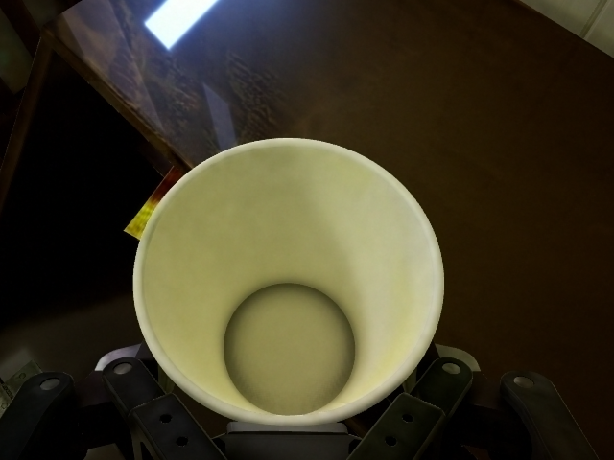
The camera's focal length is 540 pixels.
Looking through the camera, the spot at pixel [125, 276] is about 58.1 cm away.
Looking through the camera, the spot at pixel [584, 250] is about 31.8 cm away.
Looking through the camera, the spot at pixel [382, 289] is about 20.1 cm away.
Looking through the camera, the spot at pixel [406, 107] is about 36.1 cm away.
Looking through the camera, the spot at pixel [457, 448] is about 15.6 cm away.
